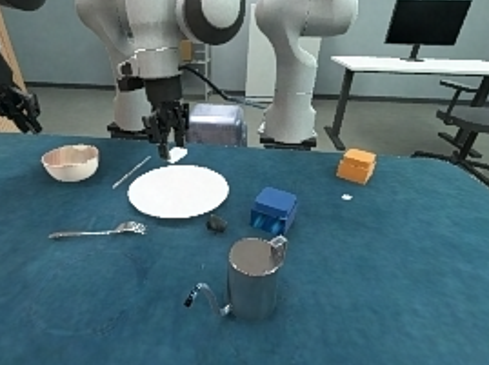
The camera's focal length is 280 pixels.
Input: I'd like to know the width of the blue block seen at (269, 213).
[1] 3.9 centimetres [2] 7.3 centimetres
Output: [2]
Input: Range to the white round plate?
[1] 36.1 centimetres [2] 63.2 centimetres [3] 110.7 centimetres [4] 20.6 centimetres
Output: [2]
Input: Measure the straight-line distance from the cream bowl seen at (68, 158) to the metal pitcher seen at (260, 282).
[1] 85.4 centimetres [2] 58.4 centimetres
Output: [2]
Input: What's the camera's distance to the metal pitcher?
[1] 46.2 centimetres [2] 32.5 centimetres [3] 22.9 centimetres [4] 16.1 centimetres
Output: [2]
